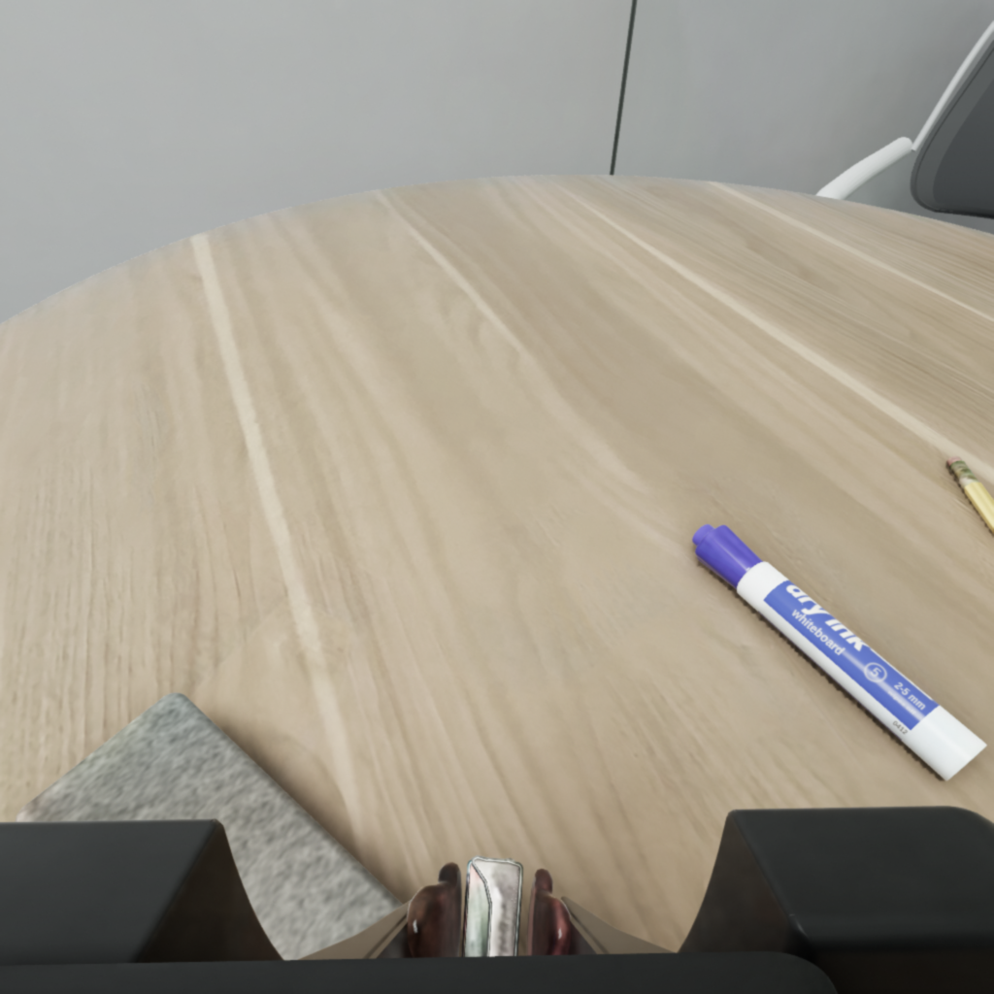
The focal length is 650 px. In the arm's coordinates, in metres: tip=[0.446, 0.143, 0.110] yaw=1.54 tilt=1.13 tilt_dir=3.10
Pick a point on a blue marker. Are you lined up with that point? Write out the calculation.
Blue marker: pixel (786, 614)
Where the gripper would land if it went straight down: (484, 971)
Error right in the image: about 0.116 m
Error up in the image: about 0.109 m
Image right, in the arm's axes = (cos(yaw), sin(yaw)) = (cos(1.54), sin(1.54)) = (0.031, 1.000)
Image up, in the arm's axes = (-sin(yaw), cos(yaw)) = (-1.000, 0.031)
Move = error right * image right + error up * image up = 0.116 * (0.031, 1.000) + 0.109 * (-1.000, 0.031) = (-0.105, 0.119) m
New position = tip + move = (0.446, 0.143) + (-0.105, 0.119) = (0.341, 0.262) m
Distance to move = sqrt((-0.105)^2 + 0.119^2) = 0.159 m
Lined up (within 0.02 m)? 0.159 >= 0.02, so no
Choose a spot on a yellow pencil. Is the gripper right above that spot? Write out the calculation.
Yellow pencil: pixel (980, 498)
Where the gripper would land if it went straight down: (484, 971)
Error right in the image: about 0.238 m
Error up in the image: about 0.184 m
Image right, in the arm's axes = (cos(yaw), sin(yaw)) = (cos(1.54), sin(1.54)) = (0.031, 1.000)
Image up, in the arm's axes = (-sin(yaw), cos(yaw)) = (-1.000, 0.031)
Move = error right * image right + error up * image up = 0.238 * (0.031, 1.000) + 0.184 * (-1.000, 0.031) = (-0.177, 0.244) m
New position = tip + move = (0.446, 0.143) + (-0.177, 0.244) = (0.269, 0.387) m
Distance to move = sqrt((-0.177)^2 + 0.244^2) = 0.301 m
Lined up (within 0.02 m)? 0.301 >= 0.02, so no
